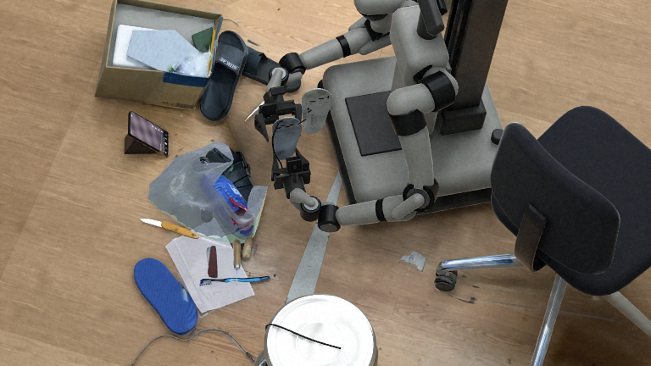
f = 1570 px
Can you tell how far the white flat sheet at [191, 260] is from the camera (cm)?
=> about 446 cm
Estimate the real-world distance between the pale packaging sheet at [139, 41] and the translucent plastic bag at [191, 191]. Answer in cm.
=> about 47 cm
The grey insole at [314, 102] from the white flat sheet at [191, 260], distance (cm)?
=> about 60 cm
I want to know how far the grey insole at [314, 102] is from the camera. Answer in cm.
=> about 424 cm
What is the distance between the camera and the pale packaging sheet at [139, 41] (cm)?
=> about 458 cm
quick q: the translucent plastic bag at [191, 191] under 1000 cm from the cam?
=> yes
